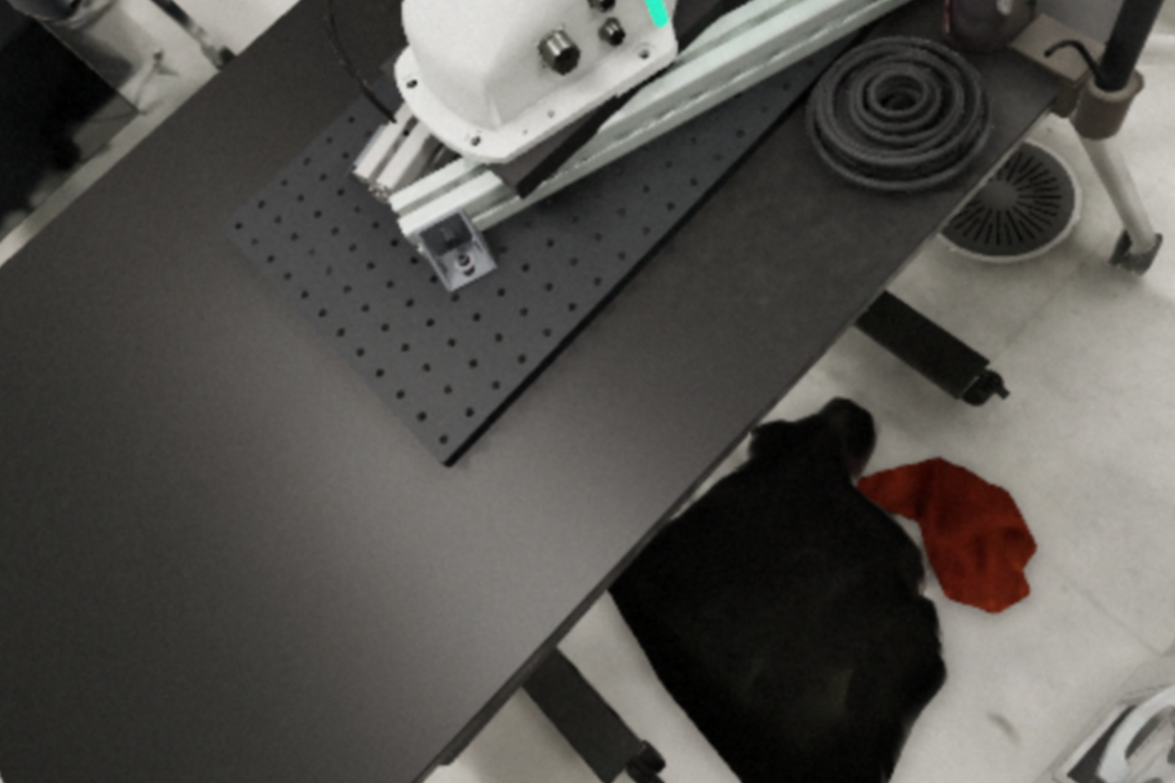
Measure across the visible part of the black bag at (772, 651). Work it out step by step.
Real size ≈ 39.3 cm
Edges: (690, 718), (911, 539)
Size in pixels = sqrt((911 - 690)^2 + (718 - 539)^2) = 284 px
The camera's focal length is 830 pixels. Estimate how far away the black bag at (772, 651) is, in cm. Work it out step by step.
Depth = focal length * real size / size in pixels = 830 * 39.3 / 284 = 114.9 cm
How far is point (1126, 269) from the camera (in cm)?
128.1
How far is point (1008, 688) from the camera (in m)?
1.12
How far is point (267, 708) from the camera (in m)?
0.54
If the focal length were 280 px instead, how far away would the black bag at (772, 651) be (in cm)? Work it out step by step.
Depth = focal length * real size / size in pixels = 280 * 39.3 / 284 = 38.7 cm
